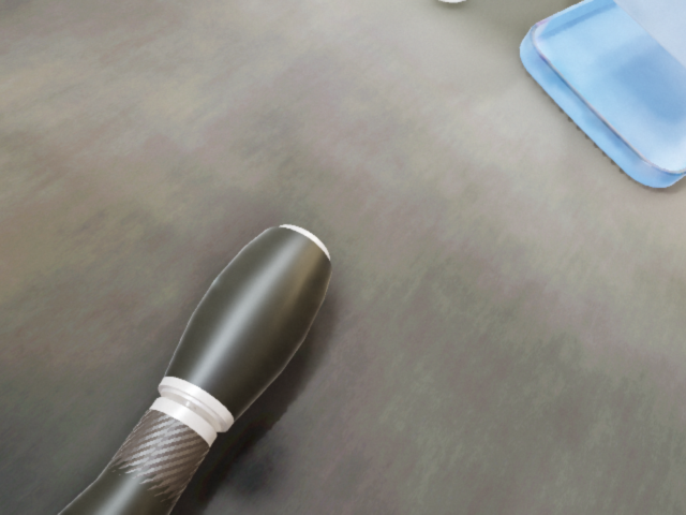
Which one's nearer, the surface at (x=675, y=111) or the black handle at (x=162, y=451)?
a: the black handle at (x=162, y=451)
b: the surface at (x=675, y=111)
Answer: a
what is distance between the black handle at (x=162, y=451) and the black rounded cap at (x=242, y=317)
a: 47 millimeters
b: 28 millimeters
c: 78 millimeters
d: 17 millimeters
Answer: b
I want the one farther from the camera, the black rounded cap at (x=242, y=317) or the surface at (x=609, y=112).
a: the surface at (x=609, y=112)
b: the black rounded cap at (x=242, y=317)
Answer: a
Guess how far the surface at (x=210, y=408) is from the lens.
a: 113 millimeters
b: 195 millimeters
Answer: a
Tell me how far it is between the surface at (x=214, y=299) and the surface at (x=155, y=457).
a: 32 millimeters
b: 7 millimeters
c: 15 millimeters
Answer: a
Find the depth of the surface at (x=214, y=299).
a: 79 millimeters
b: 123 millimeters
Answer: b
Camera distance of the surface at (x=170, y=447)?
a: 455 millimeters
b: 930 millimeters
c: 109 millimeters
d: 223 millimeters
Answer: c
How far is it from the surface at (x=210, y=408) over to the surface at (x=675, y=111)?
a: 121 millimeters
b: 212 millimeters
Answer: b
